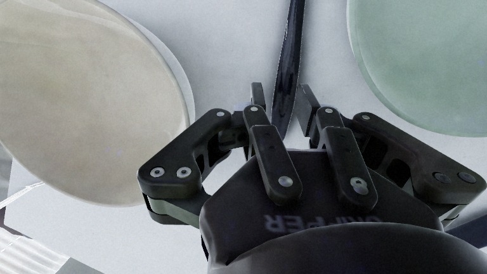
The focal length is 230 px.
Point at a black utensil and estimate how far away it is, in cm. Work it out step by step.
Pixel: (283, 98)
Opposite edges: (277, 67), (299, 71)
Span in the image = √((299 - 277)² + (71 - 67)²) = 22 px
True span ≈ 1.7 cm
Distance from the camera = focal length × true span / span in the image = 230 × 1.7 / 22 = 17.8 cm
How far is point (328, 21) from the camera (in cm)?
17.3
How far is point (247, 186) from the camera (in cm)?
8.3
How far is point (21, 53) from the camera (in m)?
0.161
